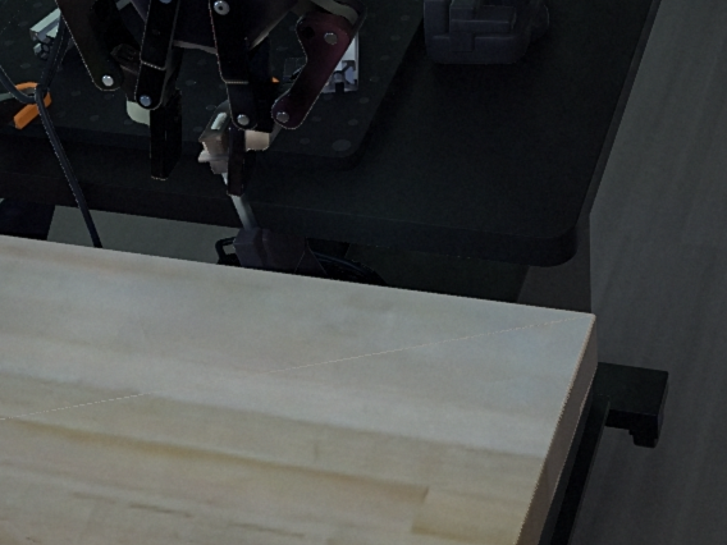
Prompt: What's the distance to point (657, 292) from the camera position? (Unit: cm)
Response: Depth: 224 cm.

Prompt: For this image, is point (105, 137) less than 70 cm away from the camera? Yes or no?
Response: no

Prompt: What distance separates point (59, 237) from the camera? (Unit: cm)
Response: About 243 cm.

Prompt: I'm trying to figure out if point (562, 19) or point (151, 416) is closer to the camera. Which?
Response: Pretty sure it's point (151, 416).

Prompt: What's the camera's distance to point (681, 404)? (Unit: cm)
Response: Close to 210 cm.

